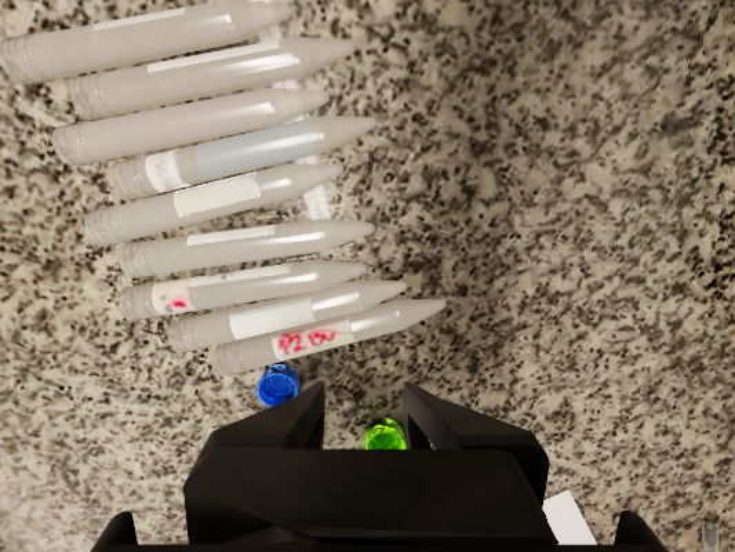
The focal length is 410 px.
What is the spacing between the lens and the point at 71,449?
234 mm

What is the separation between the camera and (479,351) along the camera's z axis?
0.741ft

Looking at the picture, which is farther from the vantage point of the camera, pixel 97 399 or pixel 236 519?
pixel 97 399

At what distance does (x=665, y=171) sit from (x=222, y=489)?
22.8 centimetres

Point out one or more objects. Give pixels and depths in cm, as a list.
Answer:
- translucent plastic tube (33,54): 16.1 cm
- clear tube (148,174): 17.6 cm

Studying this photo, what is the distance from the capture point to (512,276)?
8.44 inches

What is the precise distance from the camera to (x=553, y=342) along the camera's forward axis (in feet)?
0.742

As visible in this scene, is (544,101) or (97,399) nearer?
(544,101)

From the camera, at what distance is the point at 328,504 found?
81mm

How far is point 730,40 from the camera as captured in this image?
0.187 m

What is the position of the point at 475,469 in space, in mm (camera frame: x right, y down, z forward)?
(22, 40, 86)

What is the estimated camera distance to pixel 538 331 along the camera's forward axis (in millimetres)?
224

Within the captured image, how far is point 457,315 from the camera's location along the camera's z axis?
219mm

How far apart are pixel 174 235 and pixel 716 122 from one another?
0.261m

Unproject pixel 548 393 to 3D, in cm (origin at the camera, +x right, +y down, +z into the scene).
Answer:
(10.1, 6.6, 23.5)

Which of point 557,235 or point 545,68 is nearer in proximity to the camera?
point 545,68

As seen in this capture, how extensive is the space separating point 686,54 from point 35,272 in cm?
32.3

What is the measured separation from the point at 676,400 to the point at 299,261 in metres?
0.224
